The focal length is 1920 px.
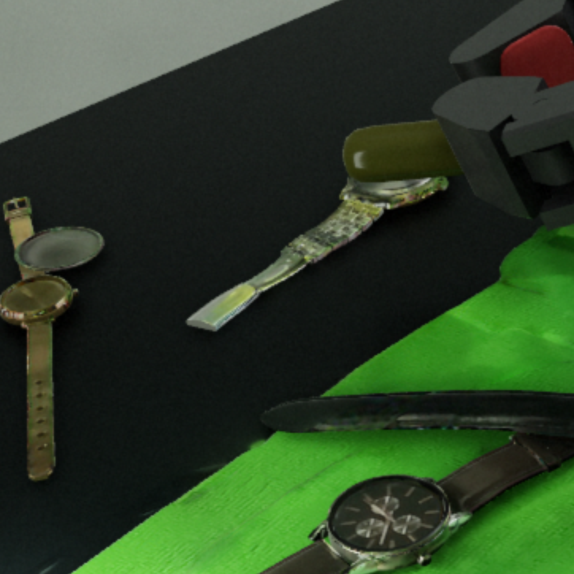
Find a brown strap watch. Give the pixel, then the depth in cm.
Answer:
(403,505), 63.3 cm

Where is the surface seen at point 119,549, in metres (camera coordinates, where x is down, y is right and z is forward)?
(0.089, -0.057, 0.654)

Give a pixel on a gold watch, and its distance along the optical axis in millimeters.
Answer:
[27,303], 794 millimeters

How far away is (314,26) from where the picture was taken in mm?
997

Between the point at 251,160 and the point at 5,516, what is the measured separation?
0.26m

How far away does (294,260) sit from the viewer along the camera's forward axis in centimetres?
79.4

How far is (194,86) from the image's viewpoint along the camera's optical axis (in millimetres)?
960

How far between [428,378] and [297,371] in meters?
0.05

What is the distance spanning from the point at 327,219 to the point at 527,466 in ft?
0.66

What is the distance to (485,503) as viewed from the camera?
2.080 feet

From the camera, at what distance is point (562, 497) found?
637mm

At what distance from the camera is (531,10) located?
2.480ft

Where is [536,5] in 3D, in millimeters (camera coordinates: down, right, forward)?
(-111, 98, 758)

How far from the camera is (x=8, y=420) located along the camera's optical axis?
28.93 inches

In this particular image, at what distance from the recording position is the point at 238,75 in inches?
37.88

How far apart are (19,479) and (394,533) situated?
0.15 m
